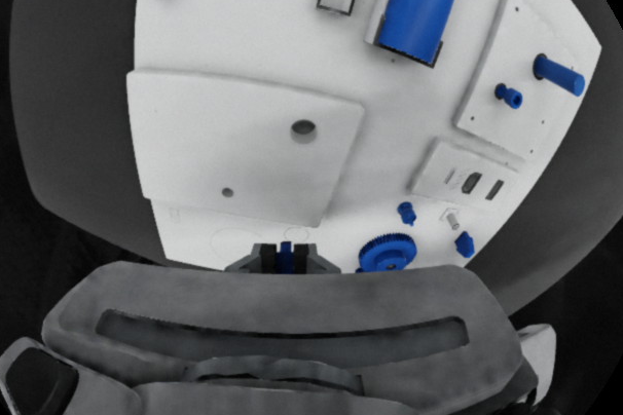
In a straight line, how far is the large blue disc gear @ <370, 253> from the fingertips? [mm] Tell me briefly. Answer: About 109 millimetres straight-line.
